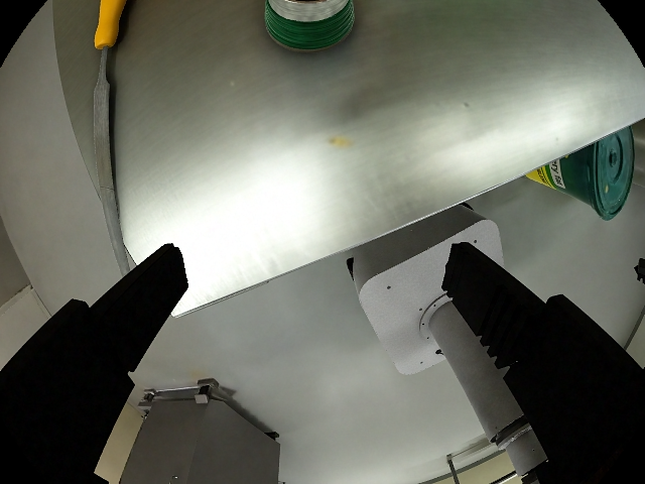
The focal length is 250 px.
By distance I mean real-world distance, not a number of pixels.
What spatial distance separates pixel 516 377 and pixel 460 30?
0.686 feet

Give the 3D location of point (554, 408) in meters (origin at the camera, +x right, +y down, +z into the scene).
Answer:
(0.045, 0.032, 0.026)

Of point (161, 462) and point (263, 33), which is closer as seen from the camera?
point (263, 33)

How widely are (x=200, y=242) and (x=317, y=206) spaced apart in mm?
93

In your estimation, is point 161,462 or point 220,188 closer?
point 220,188

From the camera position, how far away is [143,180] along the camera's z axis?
0.154 m

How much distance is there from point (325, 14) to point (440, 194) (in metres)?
0.140

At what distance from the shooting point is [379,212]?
172 millimetres

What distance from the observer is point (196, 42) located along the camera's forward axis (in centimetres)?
11.9

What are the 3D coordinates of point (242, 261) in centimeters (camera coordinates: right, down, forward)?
(-6.0, 1.5, 18.3)

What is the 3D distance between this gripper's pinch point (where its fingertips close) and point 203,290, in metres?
0.158

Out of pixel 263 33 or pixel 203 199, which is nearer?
pixel 263 33

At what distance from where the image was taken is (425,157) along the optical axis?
15.8 centimetres

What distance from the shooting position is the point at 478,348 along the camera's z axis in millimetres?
592

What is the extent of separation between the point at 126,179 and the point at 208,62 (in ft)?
0.356

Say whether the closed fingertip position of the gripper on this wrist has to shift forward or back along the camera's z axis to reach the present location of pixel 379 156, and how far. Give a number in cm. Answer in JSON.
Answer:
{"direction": "forward", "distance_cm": 8.5}

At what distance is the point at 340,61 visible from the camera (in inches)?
5.18

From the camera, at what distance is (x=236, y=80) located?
0.133 metres

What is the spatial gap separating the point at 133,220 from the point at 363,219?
18.2 centimetres

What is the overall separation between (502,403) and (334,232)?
641 mm

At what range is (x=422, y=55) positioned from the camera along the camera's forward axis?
129 millimetres

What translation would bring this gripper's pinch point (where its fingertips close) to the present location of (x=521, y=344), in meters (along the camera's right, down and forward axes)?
(0.044, 0.014, -0.033)

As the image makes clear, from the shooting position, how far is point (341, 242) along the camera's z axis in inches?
7.07

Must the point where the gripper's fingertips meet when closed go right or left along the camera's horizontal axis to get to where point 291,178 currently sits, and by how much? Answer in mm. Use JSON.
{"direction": "left", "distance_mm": 19}

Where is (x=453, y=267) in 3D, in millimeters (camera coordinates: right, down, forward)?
(40, 8, 70)
